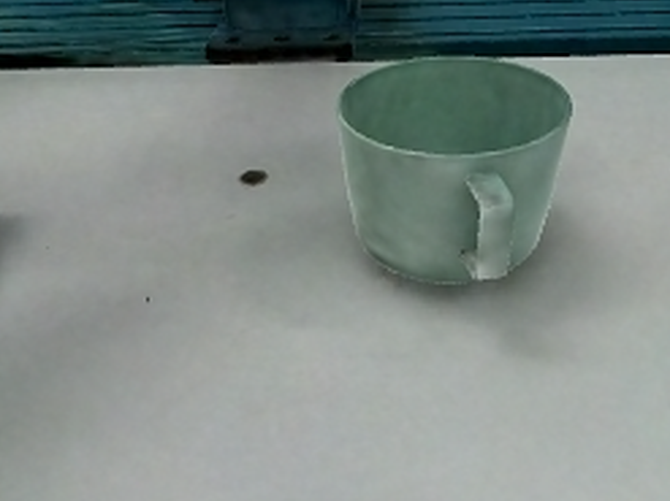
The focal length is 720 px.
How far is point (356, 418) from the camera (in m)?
0.334
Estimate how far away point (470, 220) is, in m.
0.367
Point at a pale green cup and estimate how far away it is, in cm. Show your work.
Location: (440, 218)
Opposite edges: (344, 170), (558, 170)
Size in pixels = 558 - 344 = 214 px
Physical size: about 11.3 cm
Distance from the camera = focal length * physical size / size in pixels = 720 * 11.3 / 214 = 38.0 cm
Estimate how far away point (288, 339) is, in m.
0.377
